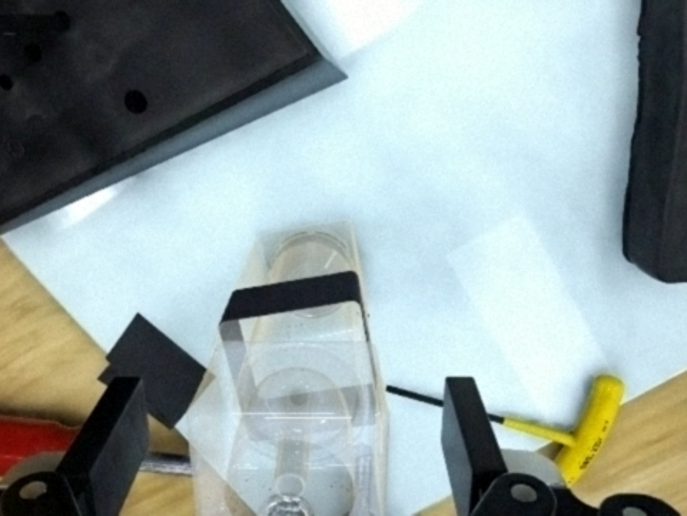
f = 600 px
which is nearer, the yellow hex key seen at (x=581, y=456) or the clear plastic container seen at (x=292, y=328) clear plastic container
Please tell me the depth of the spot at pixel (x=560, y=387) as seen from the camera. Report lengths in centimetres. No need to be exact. 31
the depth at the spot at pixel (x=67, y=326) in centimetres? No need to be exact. 30
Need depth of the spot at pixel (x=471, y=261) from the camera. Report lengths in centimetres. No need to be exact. 28
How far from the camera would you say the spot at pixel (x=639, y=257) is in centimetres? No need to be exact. 27
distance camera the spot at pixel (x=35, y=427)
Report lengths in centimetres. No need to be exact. 30
